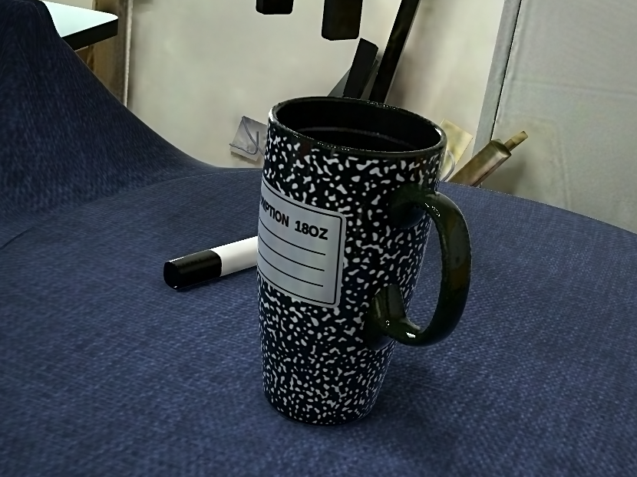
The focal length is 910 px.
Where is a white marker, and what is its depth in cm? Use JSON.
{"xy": [239, 257], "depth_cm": 61.2}
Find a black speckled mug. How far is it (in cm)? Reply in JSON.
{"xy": [354, 287], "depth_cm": 42.9}
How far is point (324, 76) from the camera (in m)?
1.77
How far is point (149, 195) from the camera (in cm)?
71.7
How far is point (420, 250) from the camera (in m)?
0.45
